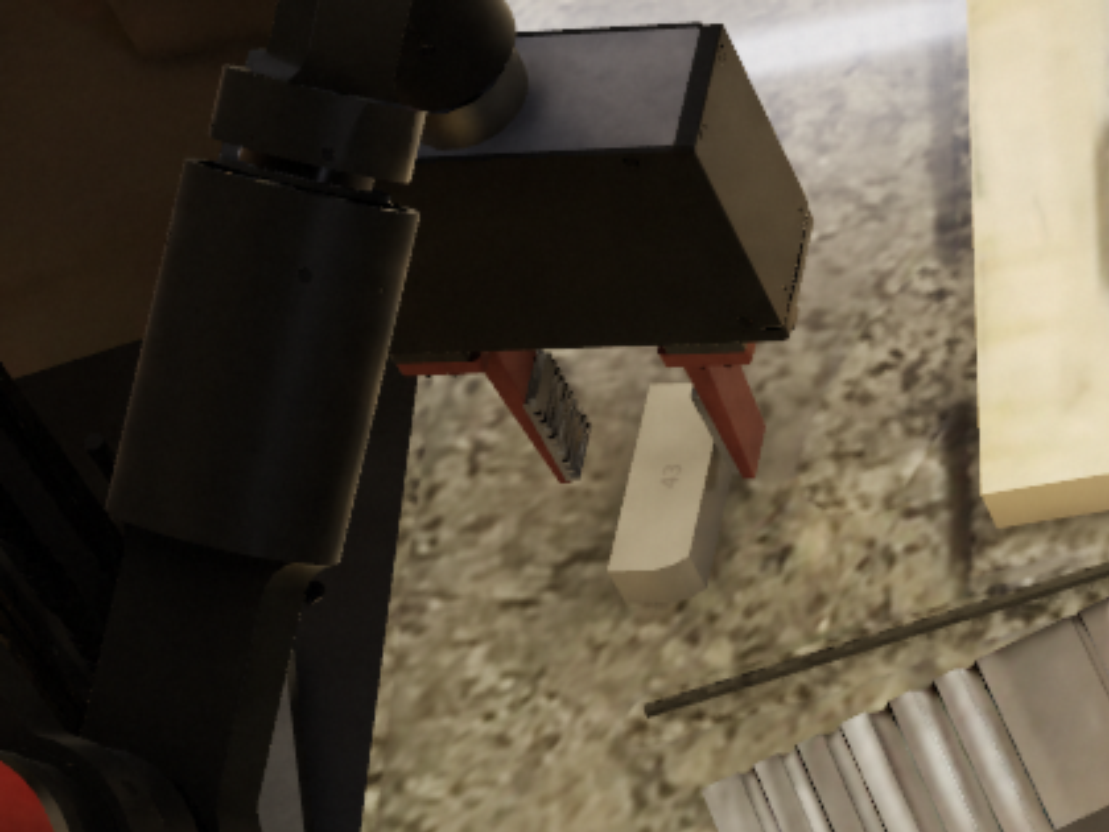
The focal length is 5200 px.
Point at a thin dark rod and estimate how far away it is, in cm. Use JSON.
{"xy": [819, 656], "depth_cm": 150.8}
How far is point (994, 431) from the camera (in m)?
1.518
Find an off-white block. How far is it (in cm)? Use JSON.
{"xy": [661, 529], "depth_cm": 153.2}
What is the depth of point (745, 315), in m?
1.428
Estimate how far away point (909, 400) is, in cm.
155.7
